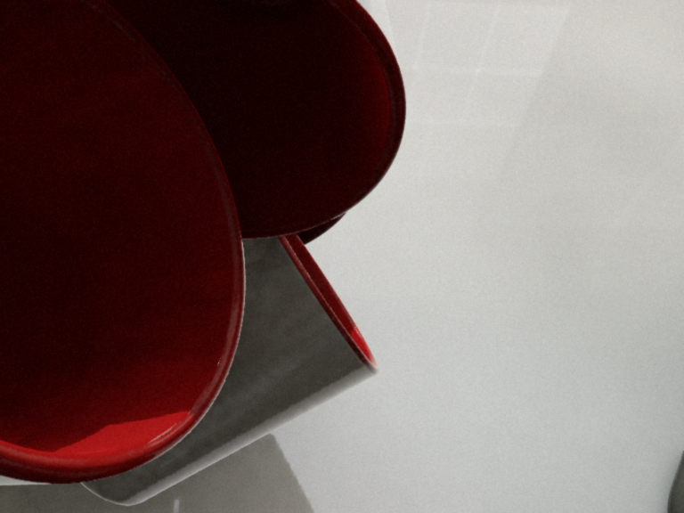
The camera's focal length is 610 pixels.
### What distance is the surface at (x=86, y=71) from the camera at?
12.9 cm.

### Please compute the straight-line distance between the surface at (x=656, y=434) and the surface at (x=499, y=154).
23.1 cm.

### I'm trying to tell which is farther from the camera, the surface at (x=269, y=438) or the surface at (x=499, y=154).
The surface at (x=499, y=154).

